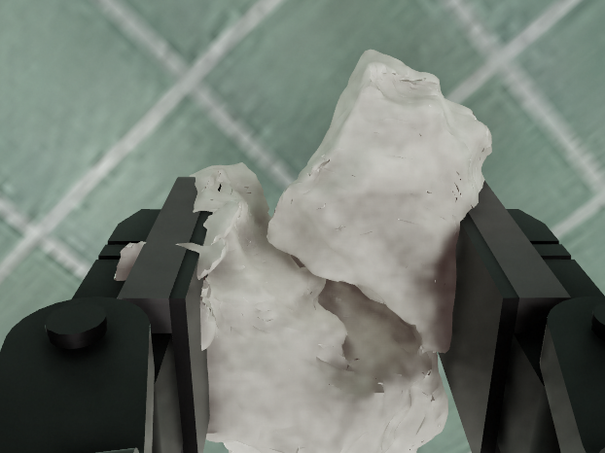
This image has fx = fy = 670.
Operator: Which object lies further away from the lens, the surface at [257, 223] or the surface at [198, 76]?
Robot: surface at [198, 76]
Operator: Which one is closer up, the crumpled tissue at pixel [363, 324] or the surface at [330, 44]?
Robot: crumpled tissue at pixel [363, 324]
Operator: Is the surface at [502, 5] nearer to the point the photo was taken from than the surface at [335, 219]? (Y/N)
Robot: N
